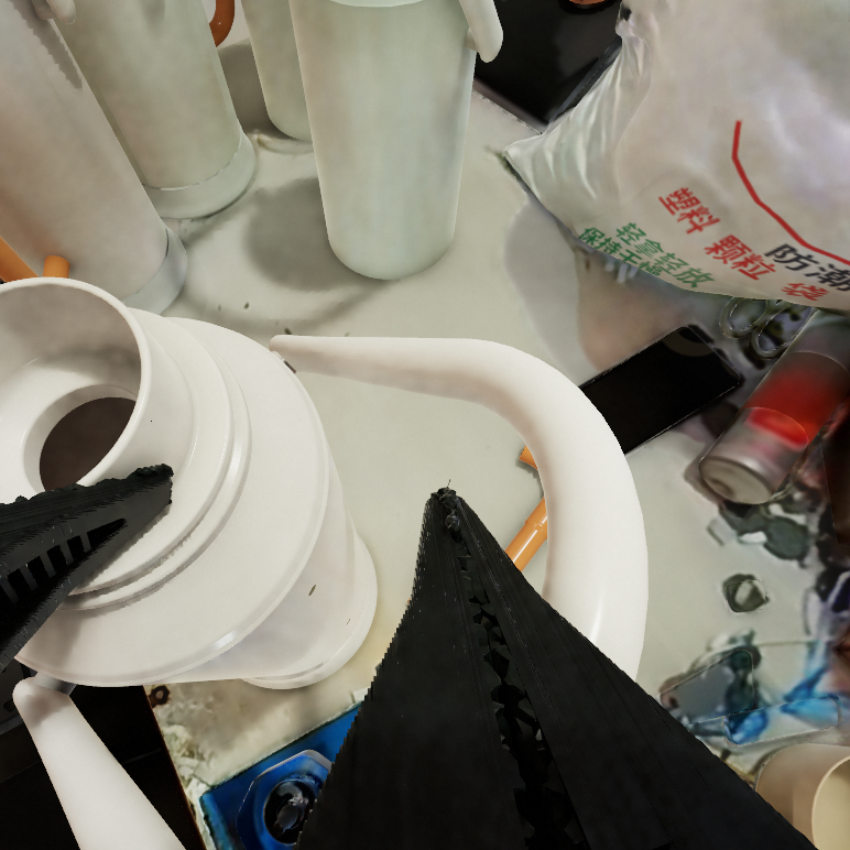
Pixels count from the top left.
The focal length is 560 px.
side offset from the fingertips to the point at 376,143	7 mm left
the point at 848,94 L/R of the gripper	Right
